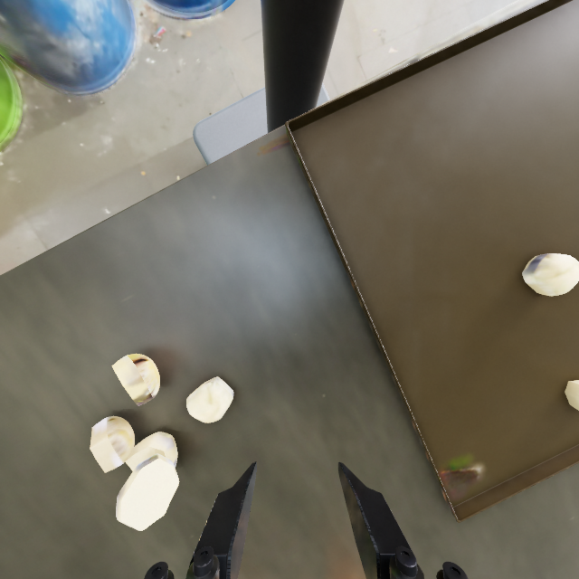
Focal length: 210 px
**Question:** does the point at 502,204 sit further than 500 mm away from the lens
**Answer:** No.

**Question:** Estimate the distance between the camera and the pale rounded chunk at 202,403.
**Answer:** About 191 mm.

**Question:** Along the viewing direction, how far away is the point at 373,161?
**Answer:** About 198 mm.

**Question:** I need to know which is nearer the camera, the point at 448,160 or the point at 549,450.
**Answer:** The point at 448,160.

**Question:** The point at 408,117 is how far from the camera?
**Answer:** About 196 mm.

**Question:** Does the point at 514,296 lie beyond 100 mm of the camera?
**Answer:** Yes.

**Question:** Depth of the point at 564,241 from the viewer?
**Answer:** About 220 mm.

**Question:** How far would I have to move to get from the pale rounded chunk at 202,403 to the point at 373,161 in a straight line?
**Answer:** About 275 mm.

